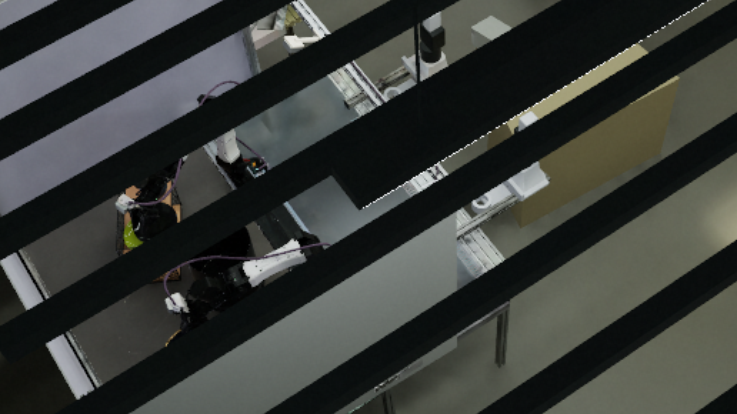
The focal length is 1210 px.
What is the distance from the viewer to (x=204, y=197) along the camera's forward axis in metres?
4.232

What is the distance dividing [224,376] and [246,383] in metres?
0.121

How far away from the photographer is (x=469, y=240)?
13.387 feet

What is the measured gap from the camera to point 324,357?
3.438 m

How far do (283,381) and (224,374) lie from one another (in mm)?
285

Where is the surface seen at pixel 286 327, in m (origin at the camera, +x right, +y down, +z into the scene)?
(-0.213, 0.313, 3.152)

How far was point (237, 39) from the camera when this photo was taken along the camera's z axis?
424.9cm

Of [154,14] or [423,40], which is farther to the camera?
[423,40]

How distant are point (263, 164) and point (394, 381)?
0.921m

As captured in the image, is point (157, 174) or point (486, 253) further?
point (486, 253)

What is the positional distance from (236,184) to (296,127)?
1.042ft

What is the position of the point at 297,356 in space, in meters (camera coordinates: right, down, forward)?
(-0.194, 0.409, 3.327)

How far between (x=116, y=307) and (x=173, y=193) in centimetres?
46.2

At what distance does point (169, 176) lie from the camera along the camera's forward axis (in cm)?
379.8

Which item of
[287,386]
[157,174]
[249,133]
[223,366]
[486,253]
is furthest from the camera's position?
[249,133]

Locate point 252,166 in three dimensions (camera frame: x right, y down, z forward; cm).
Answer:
(-41.3, -14.5, 431.4)

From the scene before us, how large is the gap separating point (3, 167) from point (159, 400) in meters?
1.345

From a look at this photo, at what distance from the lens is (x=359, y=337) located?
3.465 m

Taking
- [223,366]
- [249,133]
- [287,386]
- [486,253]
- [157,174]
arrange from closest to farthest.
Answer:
[223,366] < [287,386] < [157,174] < [486,253] < [249,133]

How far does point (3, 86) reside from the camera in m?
3.768

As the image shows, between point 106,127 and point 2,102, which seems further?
point 106,127

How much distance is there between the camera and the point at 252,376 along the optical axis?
3260 mm

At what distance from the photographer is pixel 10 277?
3065mm
